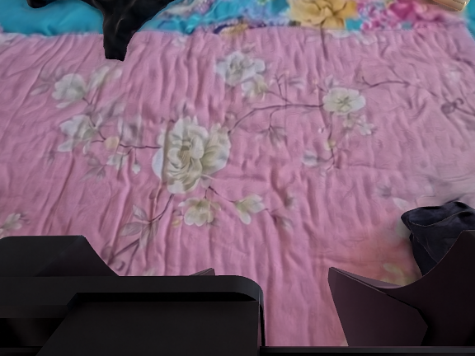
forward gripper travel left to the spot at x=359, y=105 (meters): 0.389
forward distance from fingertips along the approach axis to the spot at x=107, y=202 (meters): 0.241
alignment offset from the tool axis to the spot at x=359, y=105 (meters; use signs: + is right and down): (+0.191, -0.035)
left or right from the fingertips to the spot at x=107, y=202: left
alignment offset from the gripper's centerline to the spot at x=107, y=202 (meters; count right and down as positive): (-0.293, +0.113)
